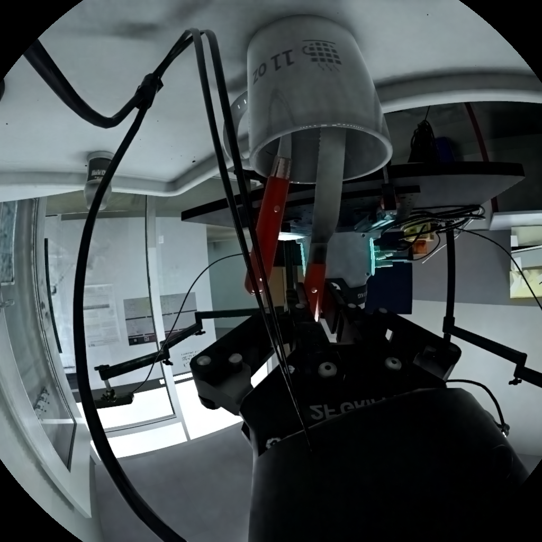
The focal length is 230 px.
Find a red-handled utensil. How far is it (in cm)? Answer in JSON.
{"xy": [269, 240], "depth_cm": 15.1}
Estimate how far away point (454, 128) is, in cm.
100.6
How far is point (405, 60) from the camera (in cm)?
9.7
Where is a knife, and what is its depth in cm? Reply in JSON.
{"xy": [324, 225], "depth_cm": 14.2}
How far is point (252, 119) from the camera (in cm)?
10.0
